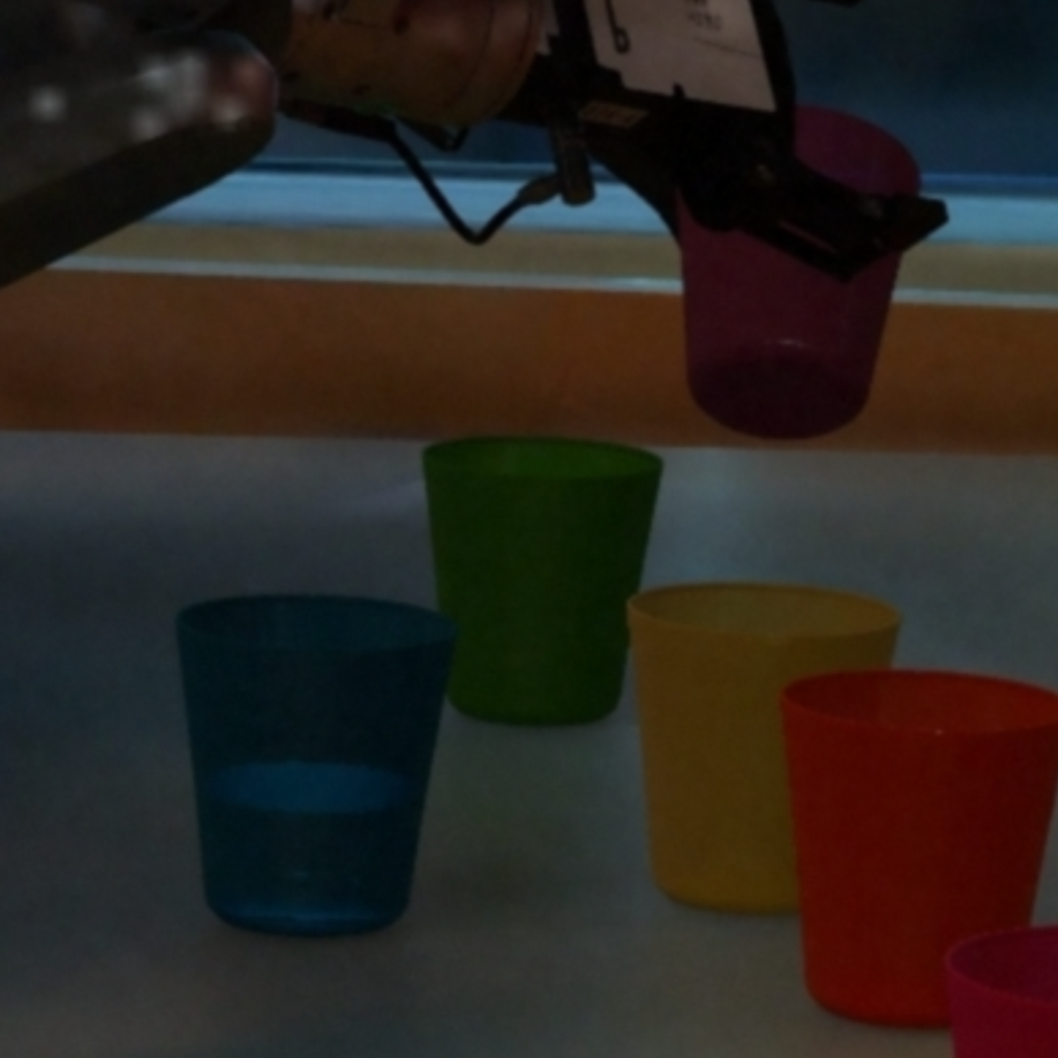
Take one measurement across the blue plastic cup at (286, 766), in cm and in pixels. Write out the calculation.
Actual size ≈ 6.5 cm
Opposite edges: (194, 766), (430, 766)
Size in pixels = 430 − 194 = 236 px
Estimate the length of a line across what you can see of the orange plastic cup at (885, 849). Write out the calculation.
Actual size ≈ 6.6 cm
Opposite edges: (796, 849), (1044, 849)
Size in pixels = 1044 − 796 = 248 px
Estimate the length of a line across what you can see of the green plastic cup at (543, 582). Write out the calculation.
Actual size ≈ 6.6 cm
Opposite edges: (436, 582), (640, 582)
Size in pixels = 640 − 436 = 204 px
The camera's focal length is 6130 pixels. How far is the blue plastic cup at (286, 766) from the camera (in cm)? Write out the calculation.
Depth = focal length × actual size ÷ size in pixels = 6130 × 6.5 ÷ 236 = 168.8 cm
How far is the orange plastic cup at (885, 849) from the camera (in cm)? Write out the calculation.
Depth = focal length × actual size ÷ size in pixels = 6130 × 6.6 ÷ 248 = 163.1 cm
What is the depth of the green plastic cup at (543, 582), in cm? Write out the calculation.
Depth = focal length × actual size ÷ size in pixels = 6130 × 6.6 ÷ 204 = 198.3 cm
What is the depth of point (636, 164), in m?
2.03
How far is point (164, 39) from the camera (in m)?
1.51
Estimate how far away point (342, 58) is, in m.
1.58
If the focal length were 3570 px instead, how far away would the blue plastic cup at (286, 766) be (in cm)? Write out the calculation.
Depth = focal length × actual size ÷ size in pixels = 3570 × 6.5 ÷ 236 = 98.3 cm
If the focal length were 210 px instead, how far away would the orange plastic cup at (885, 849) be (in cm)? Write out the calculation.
Depth = focal length × actual size ÷ size in pixels = 210 × 6.6 ÷ 248 = 5.6 cm
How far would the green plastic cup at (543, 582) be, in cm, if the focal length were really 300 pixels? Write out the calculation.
Depth = focal length × actual size ÷ size in pixels = 300 × 6.6 ÷ 204 = 9.7 cm
